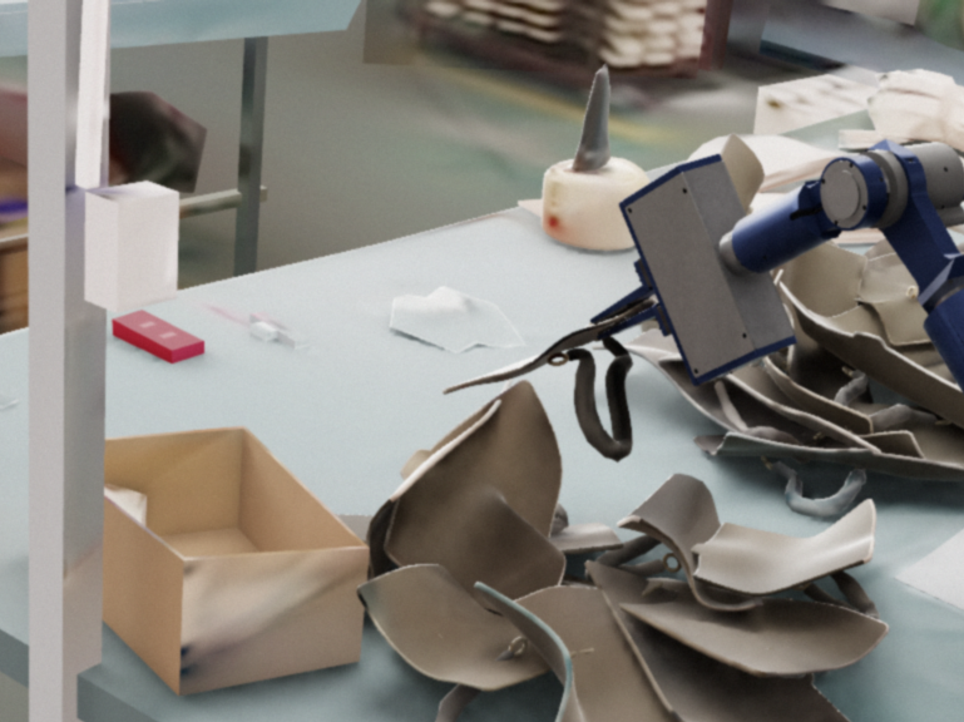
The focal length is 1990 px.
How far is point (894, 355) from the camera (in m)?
2.140
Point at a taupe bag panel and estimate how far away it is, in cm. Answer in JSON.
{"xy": [586, 413], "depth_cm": 169.0}
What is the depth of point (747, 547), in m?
1.856
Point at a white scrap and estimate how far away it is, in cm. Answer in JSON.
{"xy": [449, 321], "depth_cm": 233.8}
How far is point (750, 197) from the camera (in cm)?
247.5
